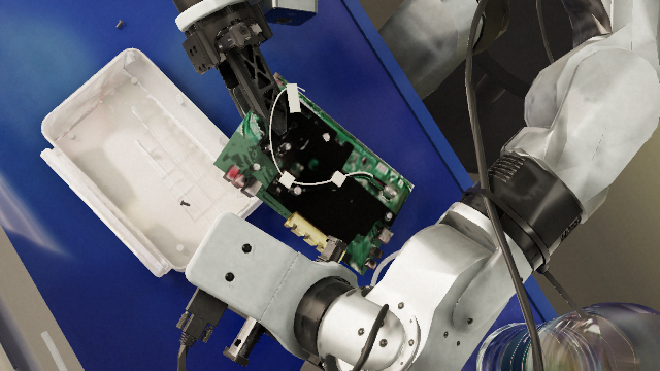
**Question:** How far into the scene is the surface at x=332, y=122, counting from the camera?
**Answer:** about 649 millimeters

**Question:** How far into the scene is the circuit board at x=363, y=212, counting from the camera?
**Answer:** about 649 millimeters

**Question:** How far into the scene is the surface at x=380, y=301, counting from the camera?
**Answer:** about 430 millimeters

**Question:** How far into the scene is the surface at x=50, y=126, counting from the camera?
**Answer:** about 681 millimeters

